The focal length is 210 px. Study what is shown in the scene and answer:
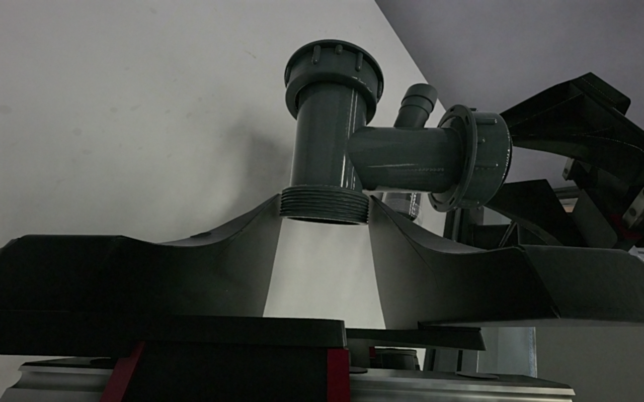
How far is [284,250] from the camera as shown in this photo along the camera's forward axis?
21.1 centimetres

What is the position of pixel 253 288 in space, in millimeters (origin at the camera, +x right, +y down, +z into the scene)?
(-32, 41, 100)

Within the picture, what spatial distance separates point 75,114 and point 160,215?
0.265ft

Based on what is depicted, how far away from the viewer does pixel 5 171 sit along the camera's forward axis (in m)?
0.12

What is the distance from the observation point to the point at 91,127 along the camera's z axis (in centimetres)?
14.3

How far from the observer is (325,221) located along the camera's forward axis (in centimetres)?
16.3

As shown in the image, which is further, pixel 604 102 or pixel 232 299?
pixel 604 102

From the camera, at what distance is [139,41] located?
6.51 inches

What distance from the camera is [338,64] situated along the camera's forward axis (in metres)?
0.12

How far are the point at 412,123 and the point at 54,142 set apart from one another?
0.22 m

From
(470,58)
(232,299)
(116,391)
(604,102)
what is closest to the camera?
(116,391)

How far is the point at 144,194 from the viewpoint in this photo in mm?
154

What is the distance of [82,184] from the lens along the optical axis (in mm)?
137

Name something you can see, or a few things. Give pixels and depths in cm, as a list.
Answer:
- union nut (479, 131): 11.3 cm

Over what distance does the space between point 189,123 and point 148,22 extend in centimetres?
8.4

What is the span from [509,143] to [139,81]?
0.818ft

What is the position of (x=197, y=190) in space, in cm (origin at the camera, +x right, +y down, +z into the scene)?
(-10.2, -0.9, 17.4)
